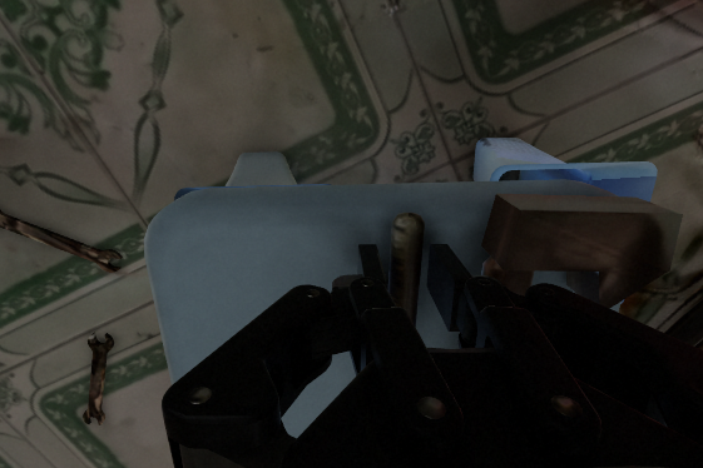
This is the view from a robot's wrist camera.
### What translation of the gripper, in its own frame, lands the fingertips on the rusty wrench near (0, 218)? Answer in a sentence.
It's 347 millimetres to the left, 35 millimetres down and 184 millimetres forward in the gripper's frame.

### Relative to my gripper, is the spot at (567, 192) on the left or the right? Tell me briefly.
From what I can see, right.

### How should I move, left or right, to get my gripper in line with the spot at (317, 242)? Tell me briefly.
From what I can see, left.

